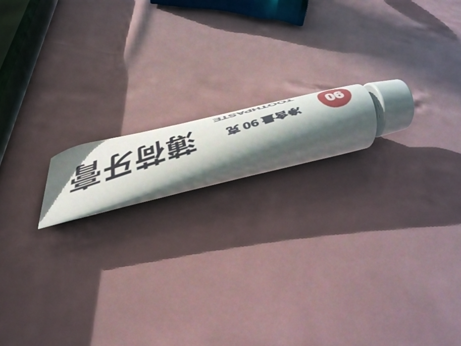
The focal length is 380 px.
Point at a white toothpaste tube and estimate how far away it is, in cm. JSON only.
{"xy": [335, 114], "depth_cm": 18.1}
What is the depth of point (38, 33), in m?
0.22
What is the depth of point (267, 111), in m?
0.18
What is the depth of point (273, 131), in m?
0.17
